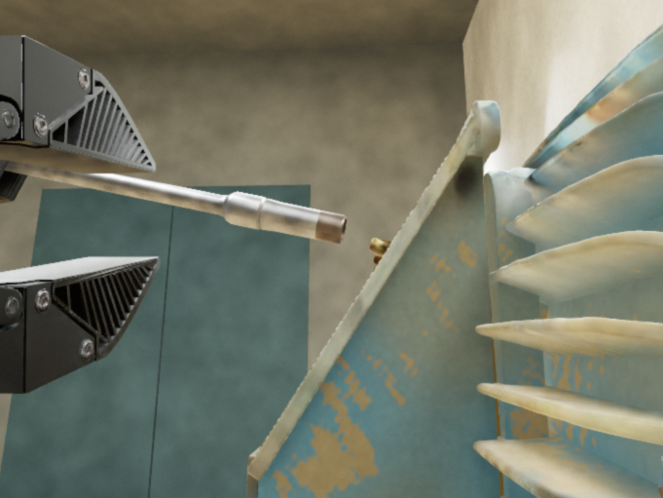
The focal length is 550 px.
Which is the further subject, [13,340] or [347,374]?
[347,374]

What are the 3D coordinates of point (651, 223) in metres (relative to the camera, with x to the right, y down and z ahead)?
(0.071, -0.006, 0.120)

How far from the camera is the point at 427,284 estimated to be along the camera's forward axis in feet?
0.586

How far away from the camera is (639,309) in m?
0.117

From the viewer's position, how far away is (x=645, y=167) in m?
0.103

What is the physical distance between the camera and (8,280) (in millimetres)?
131

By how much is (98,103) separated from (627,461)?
15.9cm

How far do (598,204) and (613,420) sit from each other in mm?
52

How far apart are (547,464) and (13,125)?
0.144 meters

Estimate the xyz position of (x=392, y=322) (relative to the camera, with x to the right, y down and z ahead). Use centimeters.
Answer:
(2.0, 2.3, 17.7)

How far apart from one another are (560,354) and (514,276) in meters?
0.027

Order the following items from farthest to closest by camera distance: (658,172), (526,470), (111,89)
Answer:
(111,89)
(526,470)
(658,172)

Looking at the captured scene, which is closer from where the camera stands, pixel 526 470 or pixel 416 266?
pixel 526 470

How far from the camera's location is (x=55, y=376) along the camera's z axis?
135mm

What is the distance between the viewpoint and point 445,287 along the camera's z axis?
178 millimetres

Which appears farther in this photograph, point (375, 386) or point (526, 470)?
point (375, 386)

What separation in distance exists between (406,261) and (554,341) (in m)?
0.058

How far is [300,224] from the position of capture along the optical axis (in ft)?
0.696

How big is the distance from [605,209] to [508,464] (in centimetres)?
6.6

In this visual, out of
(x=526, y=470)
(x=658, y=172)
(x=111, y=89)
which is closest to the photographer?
(x=658, y=172)

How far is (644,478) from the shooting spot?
4.40 inches

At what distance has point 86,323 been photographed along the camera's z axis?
0.487ft

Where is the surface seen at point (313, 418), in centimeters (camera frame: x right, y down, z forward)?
(-0.5, 5.2, 17.4)
